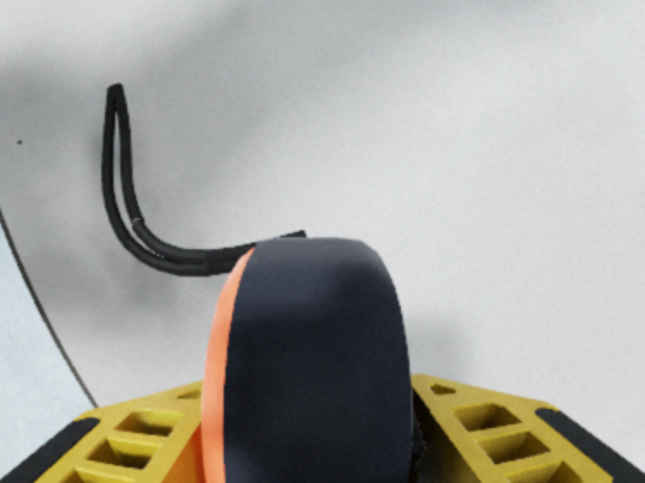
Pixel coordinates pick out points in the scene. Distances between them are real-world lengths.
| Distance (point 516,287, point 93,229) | 225 millimetres |
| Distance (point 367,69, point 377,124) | 27 millimetres |
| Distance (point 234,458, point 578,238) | 211 millimetres |
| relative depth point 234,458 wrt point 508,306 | -140 millimetres |
